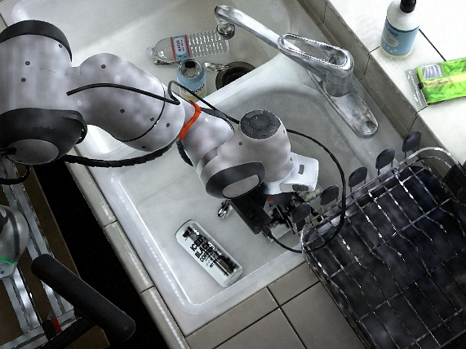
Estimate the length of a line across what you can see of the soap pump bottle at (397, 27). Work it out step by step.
True size: about 6.1 cm
Endpoints: (384, 24), (417, 32)
Apparent size = sqrt((417 - 384)^2 + (32 - 24)^2) = 34 px
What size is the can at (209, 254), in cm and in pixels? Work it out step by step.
True size: about 16.5 cm
Endpoints: (181, 225), (235, 280)
Apparent size = sqrt((235 - 181)^2 + (280 - 225)^2) = 77 px
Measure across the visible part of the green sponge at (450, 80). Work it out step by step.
True size: about 7.7 cm
Endpoints: (446, 61), (454, 99)
Apparent size = sqrt((454 - 446)^2 + (99 - 61)^2) = 39 px
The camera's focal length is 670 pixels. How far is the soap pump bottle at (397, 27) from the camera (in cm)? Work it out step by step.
Distance = focal length * true size / apparent size = 670 * 6.1 / 34 = 120.2 cm
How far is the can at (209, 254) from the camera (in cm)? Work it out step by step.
Distance = focal length * true size / apparent size = 670 * 16.5 / 77 = 143.6 cm
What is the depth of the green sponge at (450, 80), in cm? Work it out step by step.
Distance = focal length * true size / apparent size = 670 * 7.7 / 39 = 132.3 cm
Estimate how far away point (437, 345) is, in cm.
117.8
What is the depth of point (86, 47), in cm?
169.3
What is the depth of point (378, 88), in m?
1.346
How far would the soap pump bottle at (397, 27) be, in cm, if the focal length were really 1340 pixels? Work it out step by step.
Distance = focal length * true size / apparent size = 1340 * 6.1 / 34 = 240.4 cm
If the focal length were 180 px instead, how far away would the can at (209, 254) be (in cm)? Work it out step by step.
Distance = focal length * true size / apparent size = 180 * 16.5 / 77 = 38.6 cm
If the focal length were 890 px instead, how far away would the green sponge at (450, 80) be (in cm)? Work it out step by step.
Distance = focal length * true size / apparent size = 890 * 7.7 / 39 = 175.7 cm
